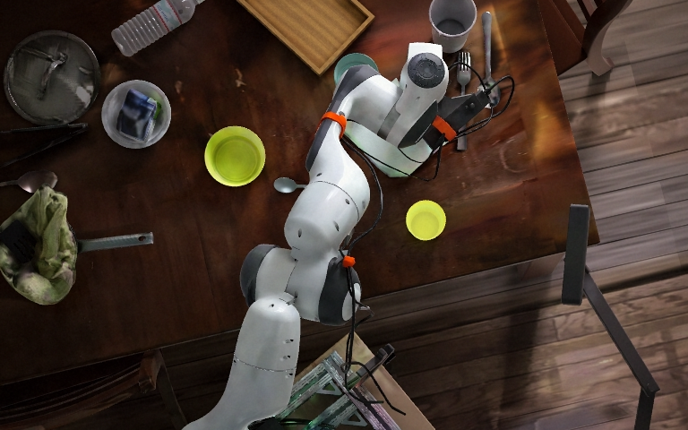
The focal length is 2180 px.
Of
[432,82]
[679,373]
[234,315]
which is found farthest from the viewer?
[679,373]

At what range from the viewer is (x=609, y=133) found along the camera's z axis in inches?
199.10

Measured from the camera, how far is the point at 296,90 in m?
4.32

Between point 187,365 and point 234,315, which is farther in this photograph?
point 187,365

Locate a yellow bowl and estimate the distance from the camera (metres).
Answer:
(228, 151), 4.299 metres

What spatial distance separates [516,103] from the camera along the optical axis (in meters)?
4.31

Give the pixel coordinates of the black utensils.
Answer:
(33,151)

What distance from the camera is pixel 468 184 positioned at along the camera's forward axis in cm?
428.6

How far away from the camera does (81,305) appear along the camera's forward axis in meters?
4.26

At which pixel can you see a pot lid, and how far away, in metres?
(57, 77), 4.317 metres

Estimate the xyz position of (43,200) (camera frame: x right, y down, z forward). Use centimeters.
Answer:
(-57.6, -2.8, 417.8)

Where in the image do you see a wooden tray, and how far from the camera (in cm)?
[293,47], 430.6 cm

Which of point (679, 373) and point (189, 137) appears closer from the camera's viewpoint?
point (189, 137)

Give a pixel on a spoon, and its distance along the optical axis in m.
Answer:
[486,30], 4.324 m

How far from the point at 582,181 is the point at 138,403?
1.27 metres

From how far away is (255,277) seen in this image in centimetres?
378.9

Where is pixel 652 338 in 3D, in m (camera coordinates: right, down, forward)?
(0.706, 0.282, 4.986)

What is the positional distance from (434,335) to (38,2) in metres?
1.25

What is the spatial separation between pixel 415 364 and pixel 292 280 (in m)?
1.27

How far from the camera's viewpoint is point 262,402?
3.74m

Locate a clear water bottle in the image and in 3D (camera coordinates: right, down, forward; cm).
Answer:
(162, 14), at (-35.6, -39.3, 428.1)

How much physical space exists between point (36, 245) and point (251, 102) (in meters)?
0.51

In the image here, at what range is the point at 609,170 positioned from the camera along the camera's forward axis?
504.4cm
